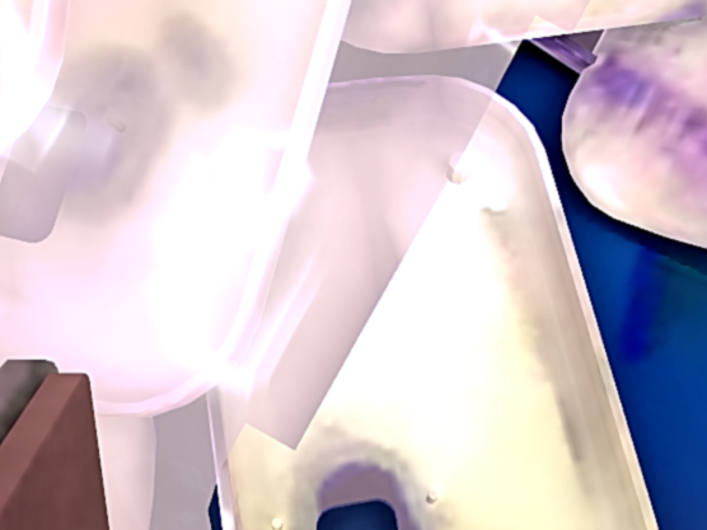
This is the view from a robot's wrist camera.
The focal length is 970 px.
How far does the camera sit from point (14, 512) (metres)? Tell me briefly. Point (14, 512) sits 0.064 meters from the camera.
I want to know how far point (422, 468) is from the camera. Give it in metres. Tell me briefly. The camera is separated from point (422, 468) by 0.115 meters.
Point (616, 473) is how far from the camera (metres)? Tell me briefly. In this image, the depth of point (616, 473) is roughly 0.113 meters.
Along the viewing direction, how far away is point (661, 432) (metres)? Tell me briefly. The camera sees point (661, 432) at a depth of 0.129 meters.
Point (679, 303) — depth (metres)? Tell me briefly. Along the camera's viewing axis, point (679, 303) is 0.133 meters out.
Camera-to-point (594, 60) range (metres)? Tell me briefly. From where the picture was taken, point (594, 60) is about 0.131 meters away.
How far is point (658, 251) from where the picture was taken (metres)? Tell me briefly. Relative to the camera, point (658, 251) sits at a depth of 0.134 meters.
How far from point (679, 303) is point (661, 432) (metres)? Tell me briefly. The distance of point (661, 432) from point (679, 303) is about 0.018 meters.
